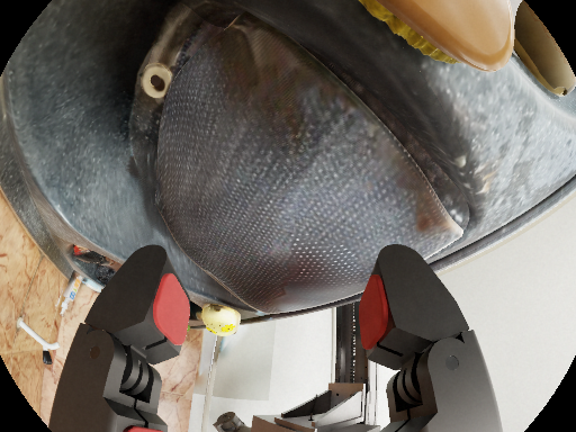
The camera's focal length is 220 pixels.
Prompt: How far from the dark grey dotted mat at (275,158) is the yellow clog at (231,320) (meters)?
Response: 0.354 m

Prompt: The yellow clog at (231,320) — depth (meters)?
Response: 0.406 m

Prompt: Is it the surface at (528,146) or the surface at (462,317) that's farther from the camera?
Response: the surface at (528,146)

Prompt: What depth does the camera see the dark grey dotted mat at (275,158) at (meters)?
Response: 0.197 m

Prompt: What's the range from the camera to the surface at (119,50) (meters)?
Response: 0.173 m

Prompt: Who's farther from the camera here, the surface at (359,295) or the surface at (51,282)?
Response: the surface at (51,282)

